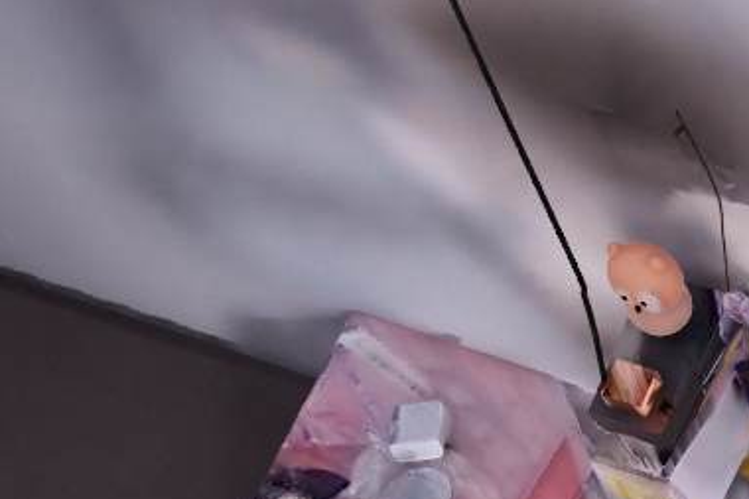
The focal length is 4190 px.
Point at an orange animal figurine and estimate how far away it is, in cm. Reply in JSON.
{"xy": [635, 267], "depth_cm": 352.8}
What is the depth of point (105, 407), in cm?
433.0
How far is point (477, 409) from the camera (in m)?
3.96
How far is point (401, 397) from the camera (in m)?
4.00
